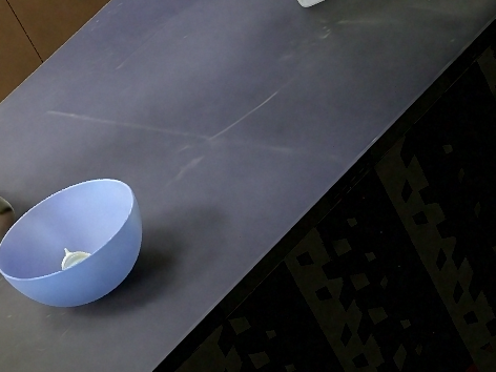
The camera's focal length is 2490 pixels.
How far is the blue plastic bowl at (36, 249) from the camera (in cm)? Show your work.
True size ≈ 14.3 cm
Opposite edges: (7, 280), (140, 214)
Size in pixels = √((140 - 7)² + (280 - 214)²) = 148 px
Distance from the camera = focal length × true size / size in pixels = 2490 × 14.3 / 148 = 240.6 cm
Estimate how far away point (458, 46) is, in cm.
247.9
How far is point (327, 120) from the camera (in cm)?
248.8
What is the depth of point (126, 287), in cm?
241.9
